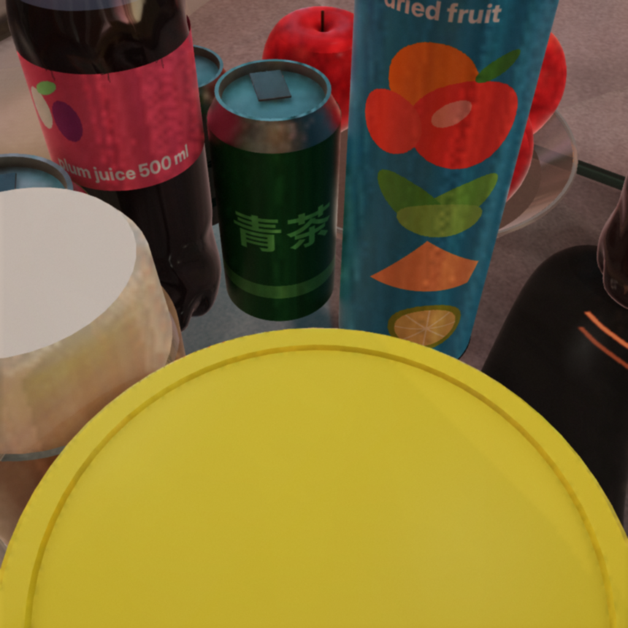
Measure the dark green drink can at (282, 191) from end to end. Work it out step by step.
Physical size ≈ 12.3 cm
Endpoints: (267, 59), (297, 318)
Size in the image = sqrt((297 - 267)^2 + (318 - 59)^2) = 261 px
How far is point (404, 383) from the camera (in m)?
0.096
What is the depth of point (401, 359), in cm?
9.8
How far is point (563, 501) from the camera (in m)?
0.085
